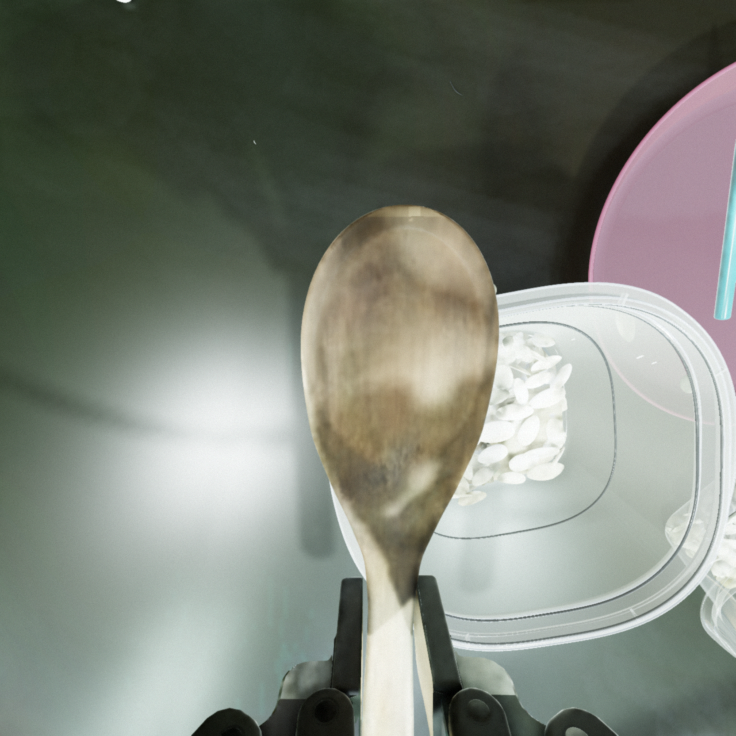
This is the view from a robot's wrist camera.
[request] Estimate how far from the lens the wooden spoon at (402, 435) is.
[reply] About 10.6 centimeters.
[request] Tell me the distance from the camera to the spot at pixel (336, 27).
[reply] About 19.9 centimeters.
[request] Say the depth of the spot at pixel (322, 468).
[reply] About 26.8 centimeters.
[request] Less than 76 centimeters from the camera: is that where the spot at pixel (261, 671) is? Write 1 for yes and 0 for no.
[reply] 1
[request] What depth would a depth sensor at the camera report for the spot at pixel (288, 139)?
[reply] About 21.3 centimeters.
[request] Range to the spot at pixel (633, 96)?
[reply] About 20.4 centimeters.
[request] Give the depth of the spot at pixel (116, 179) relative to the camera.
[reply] About 22.1 centimeters.
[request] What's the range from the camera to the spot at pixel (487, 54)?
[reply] About 20.0 centimeters.
